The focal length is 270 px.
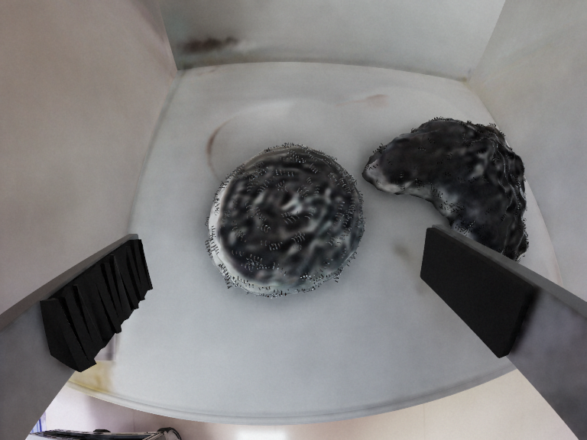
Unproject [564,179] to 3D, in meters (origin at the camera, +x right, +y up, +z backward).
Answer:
(0.222, 0.033, -0.136)

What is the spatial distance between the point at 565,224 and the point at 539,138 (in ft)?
0.261

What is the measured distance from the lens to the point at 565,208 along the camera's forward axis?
0.138 meters

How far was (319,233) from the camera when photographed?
0.119 m

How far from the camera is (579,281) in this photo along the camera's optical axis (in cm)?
11.8

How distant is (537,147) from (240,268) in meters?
0.263

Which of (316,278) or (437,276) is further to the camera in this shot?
(316,278)

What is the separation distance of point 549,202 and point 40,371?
0.304 m

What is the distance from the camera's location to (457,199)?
147mm

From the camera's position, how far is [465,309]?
60mm

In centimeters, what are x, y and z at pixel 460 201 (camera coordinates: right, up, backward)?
(10.6, 1.2, -14.7)

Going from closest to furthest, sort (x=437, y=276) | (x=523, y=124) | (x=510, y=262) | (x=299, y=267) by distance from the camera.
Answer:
(x=510, y=262), (x=437, y=276), (x=299, y=267), (x=523, y=124)

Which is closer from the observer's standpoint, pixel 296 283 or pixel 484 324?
pixel 484 324

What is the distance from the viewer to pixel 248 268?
11.6 cm

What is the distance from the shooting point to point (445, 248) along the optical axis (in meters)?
0.072

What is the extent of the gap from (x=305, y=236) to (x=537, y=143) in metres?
0.232

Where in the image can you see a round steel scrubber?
[257,241]

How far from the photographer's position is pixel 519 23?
13.9cm
